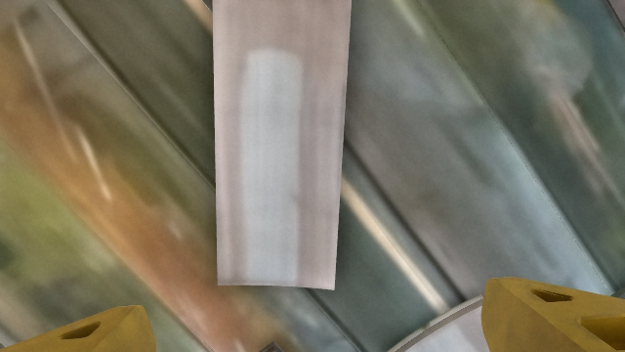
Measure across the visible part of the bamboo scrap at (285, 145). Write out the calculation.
Physical size ≈ 4.4 cm
Endpoints: (214, 145), (342, 145)
Size in the image = 342 − 214 = 128 px
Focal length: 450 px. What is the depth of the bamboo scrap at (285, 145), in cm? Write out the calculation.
Depth = focal length × physical size / size in the image = 450 × 4.4 / 128 = 15.5 cm
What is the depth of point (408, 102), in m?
0.157
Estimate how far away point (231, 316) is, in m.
0.175
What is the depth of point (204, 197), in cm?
16.9
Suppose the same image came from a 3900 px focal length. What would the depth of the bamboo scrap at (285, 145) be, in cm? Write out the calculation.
Depth = focal length × physical size / size in the image = 3900 × 4.4 / 128 = 134.1 cm
